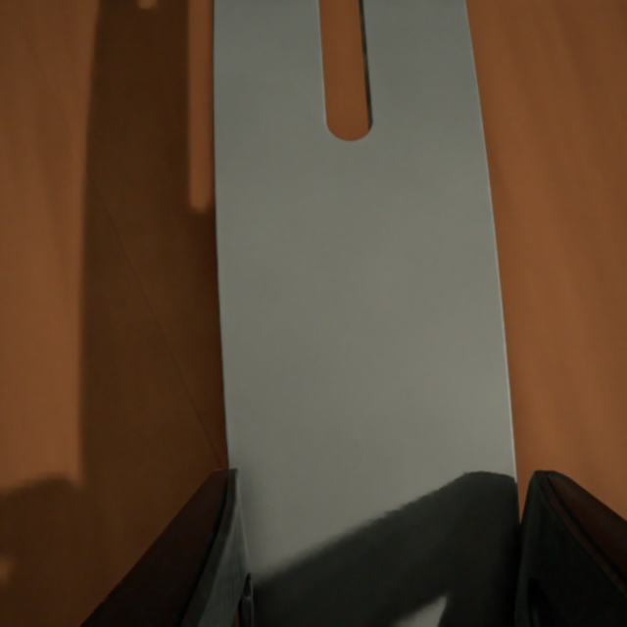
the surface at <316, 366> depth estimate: 9 cm
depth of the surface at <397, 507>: 9 cm
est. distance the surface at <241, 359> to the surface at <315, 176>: 3 cm
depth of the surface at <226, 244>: 10 cm
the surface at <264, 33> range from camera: 11 cm
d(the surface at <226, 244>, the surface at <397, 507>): 4 cm
